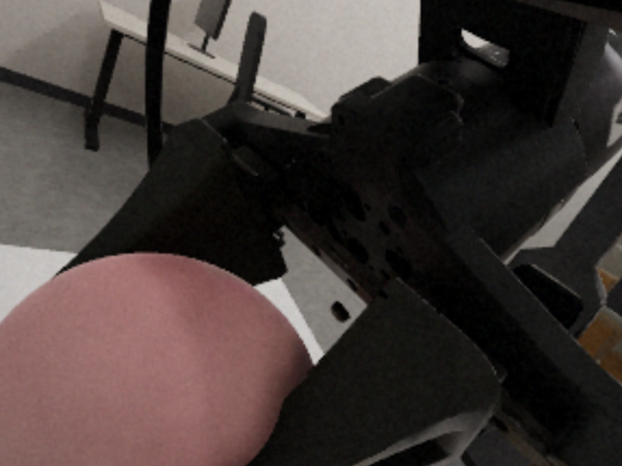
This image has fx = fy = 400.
Taking 7.4 cm as the threshold, is the round pinkish-red toy @ 53,460 beyond it from the camera? Return a boolean.
false
what depth is the spot at pixel 469,317 at
Tell me briefly.
8.3 cm from the camera.
Quick one: depth of the spot at pixel 430,176? Answer in a sentence.
Its depth is about 7.8 cm.
